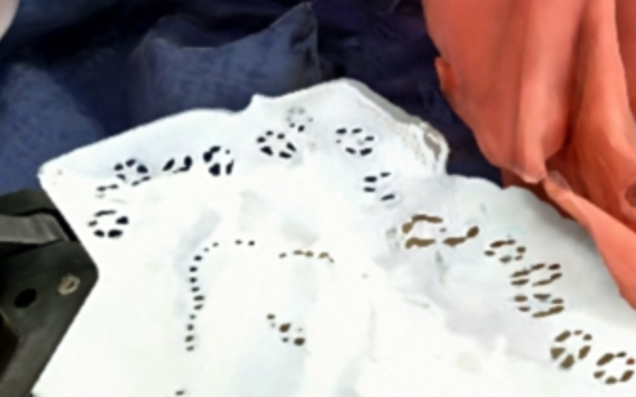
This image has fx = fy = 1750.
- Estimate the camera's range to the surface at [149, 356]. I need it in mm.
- Estimated at 512 mm.
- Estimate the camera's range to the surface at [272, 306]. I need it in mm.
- Estimated at 525 mm.
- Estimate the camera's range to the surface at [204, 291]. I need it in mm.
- Estimated at 526 mm.
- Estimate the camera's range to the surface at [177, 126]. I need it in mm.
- Estimated at 558 mm.
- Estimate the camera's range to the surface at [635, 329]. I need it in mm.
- Estimated at 540 mm.
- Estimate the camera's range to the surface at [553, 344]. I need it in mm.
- Estimated at 537 mm.
